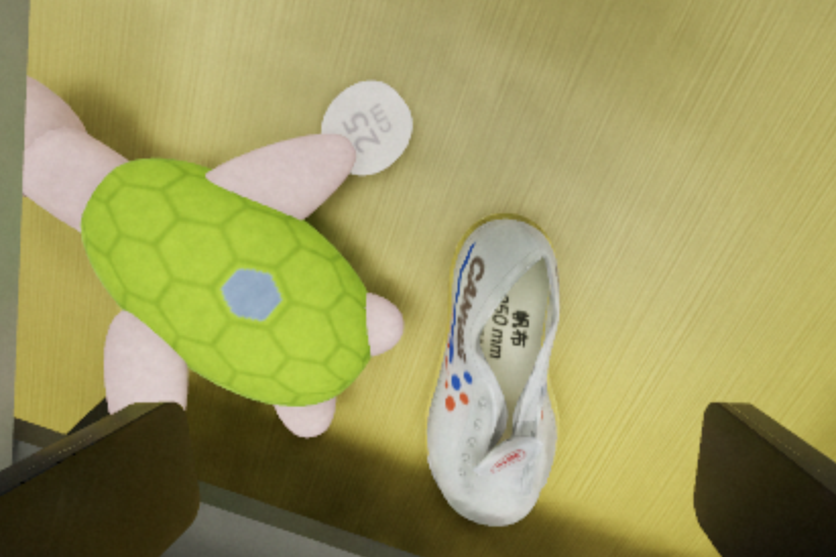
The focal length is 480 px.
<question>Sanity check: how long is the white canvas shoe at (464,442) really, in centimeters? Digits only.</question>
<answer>23.3</answer>
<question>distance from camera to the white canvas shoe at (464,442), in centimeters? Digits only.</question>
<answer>32.7</answer>
